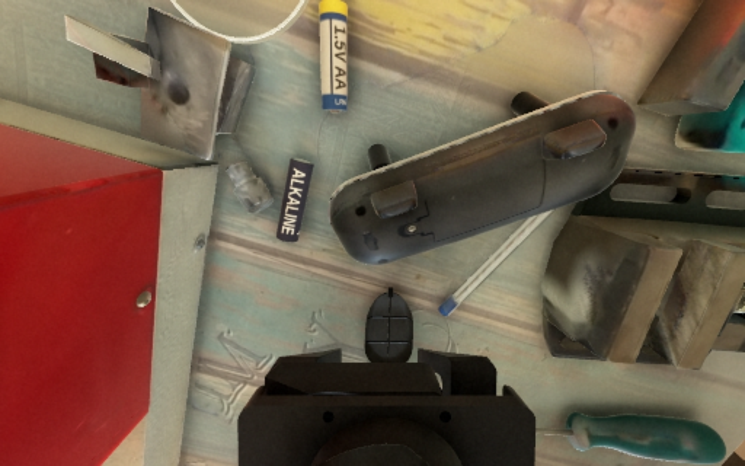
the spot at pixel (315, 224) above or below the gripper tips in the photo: above
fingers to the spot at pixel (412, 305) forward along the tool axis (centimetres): 0.5
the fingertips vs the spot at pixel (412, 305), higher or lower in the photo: lower
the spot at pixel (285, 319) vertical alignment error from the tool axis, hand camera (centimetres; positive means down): -2.4
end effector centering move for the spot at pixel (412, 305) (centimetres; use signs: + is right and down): [2.3, -3.6]
